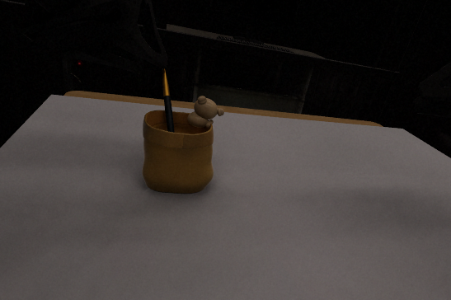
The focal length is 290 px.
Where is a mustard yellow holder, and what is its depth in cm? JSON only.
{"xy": [170, 158], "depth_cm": 30.6}
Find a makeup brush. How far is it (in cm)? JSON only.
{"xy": [167, 112], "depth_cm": 33.4}
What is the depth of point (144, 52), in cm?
25.8
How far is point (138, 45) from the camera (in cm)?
24.3
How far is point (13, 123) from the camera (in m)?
1.403
